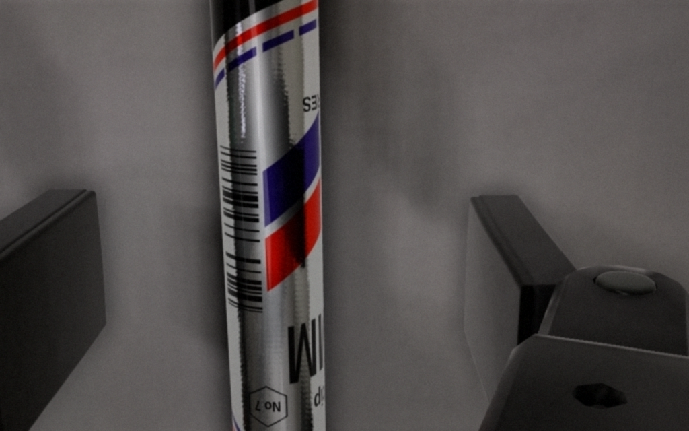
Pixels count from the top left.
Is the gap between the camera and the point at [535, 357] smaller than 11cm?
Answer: yes
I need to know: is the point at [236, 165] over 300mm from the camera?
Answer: no
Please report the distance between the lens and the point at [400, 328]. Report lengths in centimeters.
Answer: 13.6
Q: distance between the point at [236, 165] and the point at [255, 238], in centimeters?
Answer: 1.1
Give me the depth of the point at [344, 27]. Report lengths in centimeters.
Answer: 12.2
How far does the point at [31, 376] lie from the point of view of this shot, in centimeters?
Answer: 9.1
